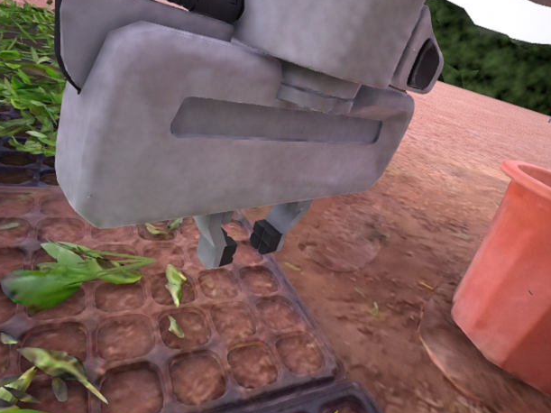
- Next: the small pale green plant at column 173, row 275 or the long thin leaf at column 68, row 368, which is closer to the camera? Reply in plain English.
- Of the small pale green plant at column 173, row 275 and the long thin leaf at column 68, row 368, the camera is closer to the long thin leaf.
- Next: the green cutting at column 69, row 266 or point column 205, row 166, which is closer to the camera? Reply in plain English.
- Of the green cutting at column 69, row 266 and point column 205, row 166, the camera is closer to point column 205, row 166.
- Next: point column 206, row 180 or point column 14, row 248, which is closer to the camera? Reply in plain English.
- Of point column 206, row 180 and point column 14, row 248, the camera is closer to point column 206, row 180.
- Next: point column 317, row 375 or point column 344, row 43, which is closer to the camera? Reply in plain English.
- Of point column 317, row 375 and point column 344, row 43, the camera is closer to point column 344, row 43.
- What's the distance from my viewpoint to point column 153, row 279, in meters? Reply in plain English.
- The distance between the lens and point column 153, row 279 is 0.306 meters.
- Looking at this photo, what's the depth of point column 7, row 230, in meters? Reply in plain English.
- The camera depth at point column 7, row 230 is 0.301 meters.
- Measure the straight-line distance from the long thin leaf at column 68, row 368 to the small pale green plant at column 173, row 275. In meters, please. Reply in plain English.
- As the crow flies, the long thin leaf at column 68, row 368 to the small pale green plant at column 173, row 275 is 0.106 meters.
